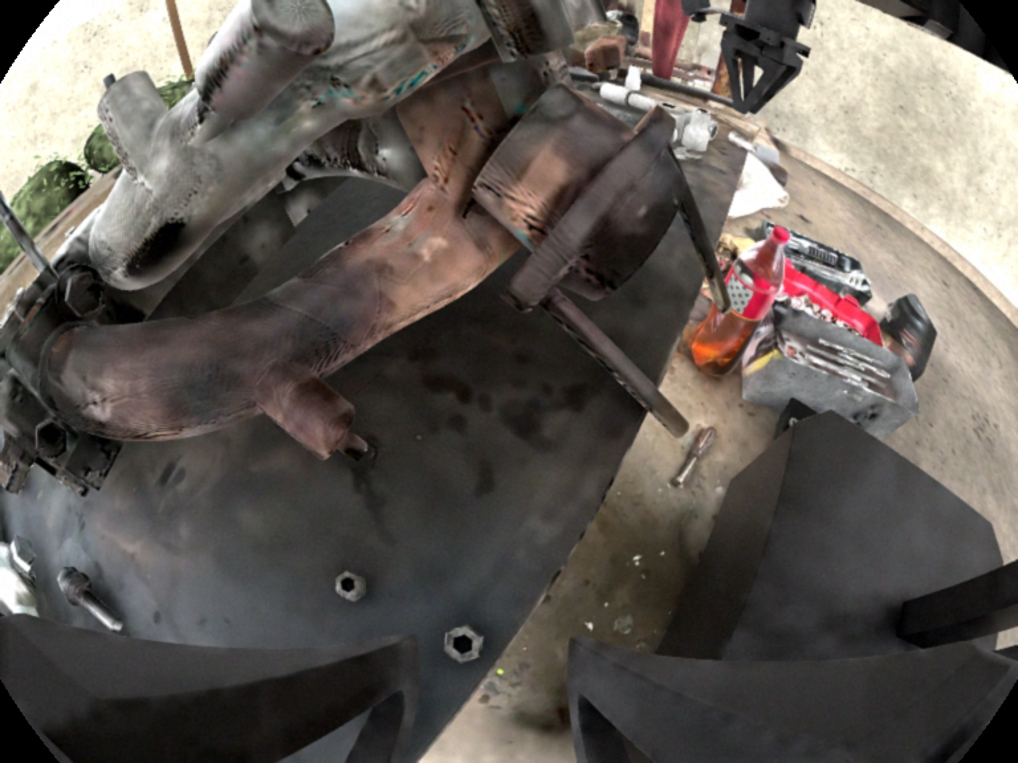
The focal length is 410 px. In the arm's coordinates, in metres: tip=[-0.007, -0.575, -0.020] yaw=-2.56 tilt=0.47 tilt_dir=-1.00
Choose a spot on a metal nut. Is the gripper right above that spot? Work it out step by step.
Metal nut: pixel (451, 652)
Where the gripper would land: (497, 652)
Error right in the picture ≈ -0.013 m
Error up in the picture ≈ 0.000 m
Picture right, in the arm's axes = (cos(yaw), sin(yaw)) = (cos(-2.56), sin(-2.56)) = (-0.836, -0.549)
Picture up, in the arm's axes = (-sin(yaw), cos(yaw)) = (0.549, -0.836)
Move = error right · picture right + error up · picture up = -0.013 · (-0.836, -0.549) + 0.000 · (0.549, -0.836) = (0.011, 0.007) m
Goal = tip + move = (-0.007, -0.575) + (0.011, 0.007) = (0.004, -0.568) m
Length of the move = √(0.011² + 0.007²) = 0.013 m
Lined up (within 0.02 m)? 0.013 < 0.02, so yes
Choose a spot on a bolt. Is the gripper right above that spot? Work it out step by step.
Bolt: pixel (115, 621)
Where the gripper would land: (497, 652)
Error right in the picture ≈ -0.158 m
Error up in the picture ≈ -0.022 m, ignoring height (the point only appears above the landing spot because of the viewpoint)
Picture right, in the arm's axes = (cos(yaw), sin(yaw)) = (cos(-2.56), sin(-2.56)) = (-0.836, -0.549)
Picture up, in the arm's axes = (-sin(yaw), cos(yaw)) = (0.549, -0.836)
Move = error right · picture right + error up · picture up = -0.158 · (-0.836, -0.549) + (-0.022) · (0.549, -0.836) = (0.120, 0.105) m
Goal = tip + move = (-0.007, -0.575) + (0.120, 0.105) = (0.113, -0.470) m
Length of the move = √(0.120² + 0.105²) = 0.159 m
Lined up (within 0.02 m)? 0.159 ≥ 0.02, so no
